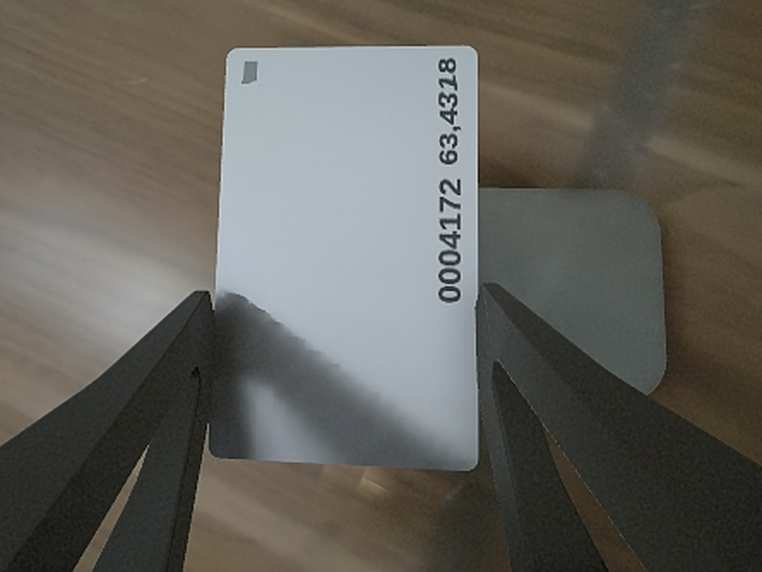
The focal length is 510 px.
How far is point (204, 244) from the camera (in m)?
0.188
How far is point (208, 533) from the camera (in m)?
0.173
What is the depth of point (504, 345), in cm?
8.5
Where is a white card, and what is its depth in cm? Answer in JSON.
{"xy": [327, 329], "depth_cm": 10.5}
